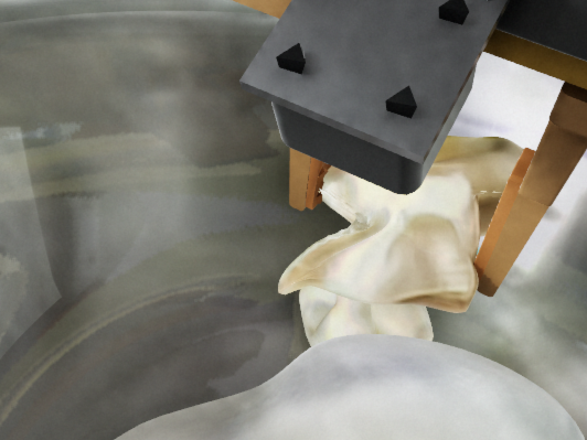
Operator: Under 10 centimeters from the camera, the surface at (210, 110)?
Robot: no
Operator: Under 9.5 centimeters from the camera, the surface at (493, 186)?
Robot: no
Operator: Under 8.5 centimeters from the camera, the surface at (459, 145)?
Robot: no
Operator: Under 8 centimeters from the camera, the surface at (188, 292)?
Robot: no
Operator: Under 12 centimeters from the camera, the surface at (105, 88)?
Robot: no
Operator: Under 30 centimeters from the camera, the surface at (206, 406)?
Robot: yes
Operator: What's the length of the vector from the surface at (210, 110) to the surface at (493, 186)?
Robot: 8.2 centimeters or so.
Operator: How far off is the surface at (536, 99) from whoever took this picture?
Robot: Approximately 20.5 centimeters.
